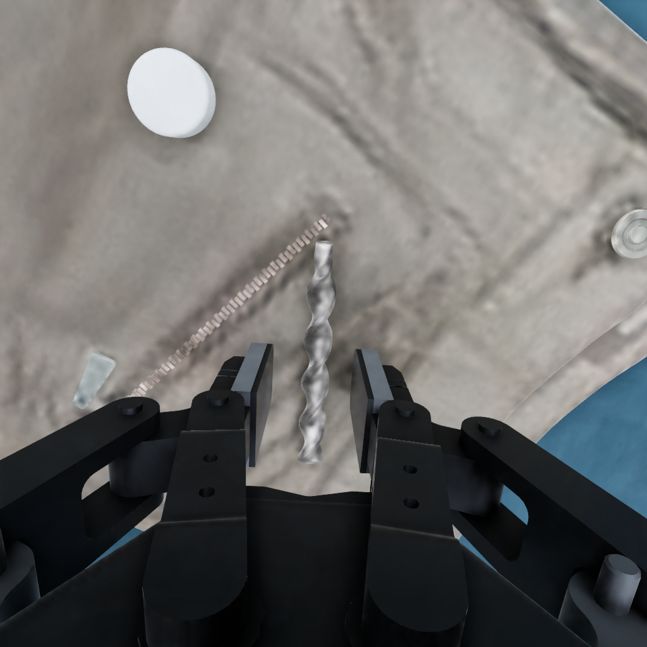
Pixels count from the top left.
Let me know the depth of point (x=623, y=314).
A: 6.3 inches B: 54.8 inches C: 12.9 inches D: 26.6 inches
A
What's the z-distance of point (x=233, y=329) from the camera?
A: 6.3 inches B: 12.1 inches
A
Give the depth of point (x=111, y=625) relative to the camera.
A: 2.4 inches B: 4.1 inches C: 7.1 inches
A
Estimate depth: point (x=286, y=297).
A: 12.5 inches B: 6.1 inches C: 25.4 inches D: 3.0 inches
B
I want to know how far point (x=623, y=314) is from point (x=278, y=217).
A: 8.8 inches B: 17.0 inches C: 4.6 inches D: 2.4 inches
C
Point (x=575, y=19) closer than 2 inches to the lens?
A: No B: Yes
A
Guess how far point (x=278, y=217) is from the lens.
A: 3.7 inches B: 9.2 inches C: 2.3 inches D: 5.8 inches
D
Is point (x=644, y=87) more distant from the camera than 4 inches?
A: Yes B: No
A
